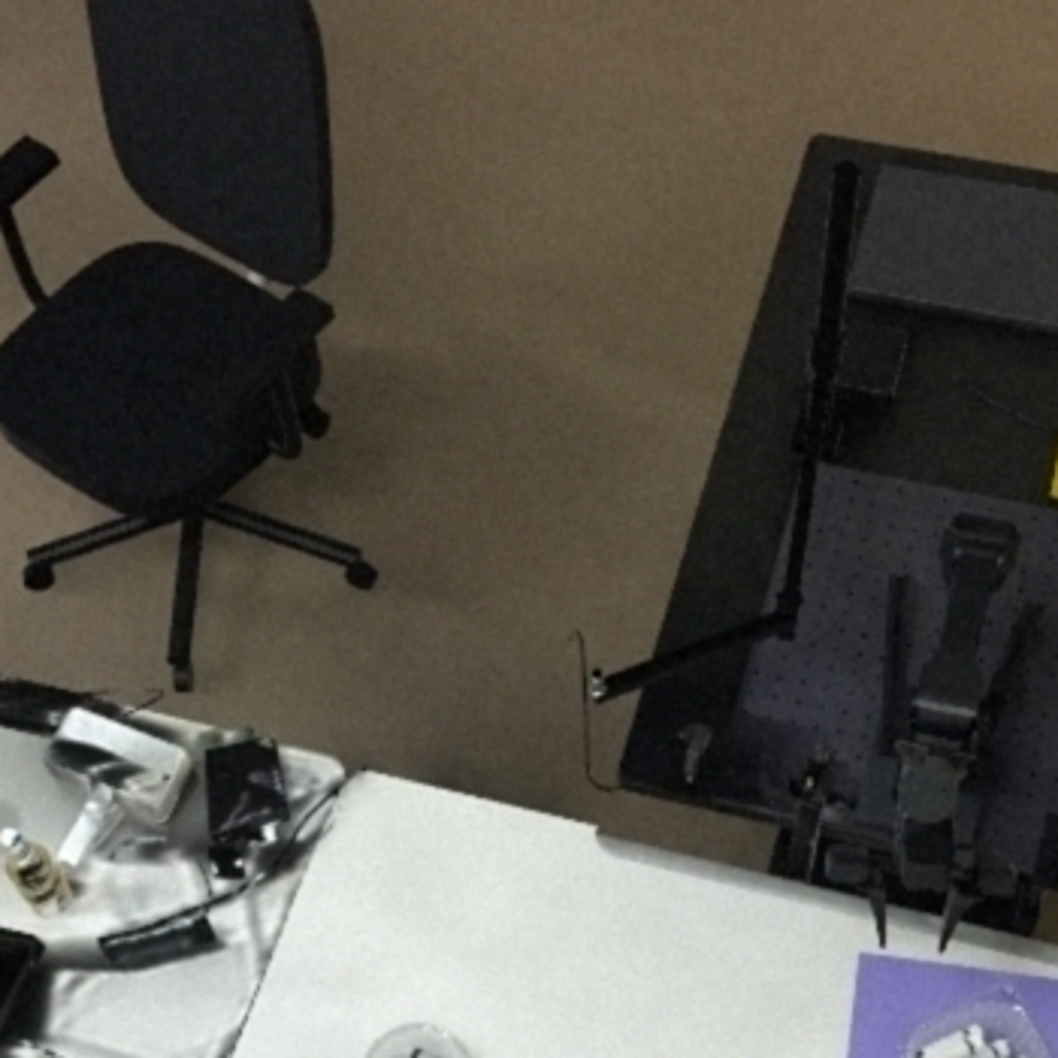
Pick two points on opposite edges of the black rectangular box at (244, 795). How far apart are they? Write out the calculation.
True size ≈ 13.6 cm
Endpoints: (236, 744), (253, 847)
Size in pixels = sqrt((253 - 236)^2 + (847 - 744)^2) = 104 px
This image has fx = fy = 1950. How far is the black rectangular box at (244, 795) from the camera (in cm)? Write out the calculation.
Depth = focal length * true size / size in pixels = 1950 * 13.6 / 104 = 255.0 cm
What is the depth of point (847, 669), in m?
2.441
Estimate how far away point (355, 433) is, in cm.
366.2
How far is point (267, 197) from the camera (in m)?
2.966
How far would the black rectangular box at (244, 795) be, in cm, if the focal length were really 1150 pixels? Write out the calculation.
Depth = focal length * true size / size in pixels = 1150 * 13.6 / 104 = 150.4 cm
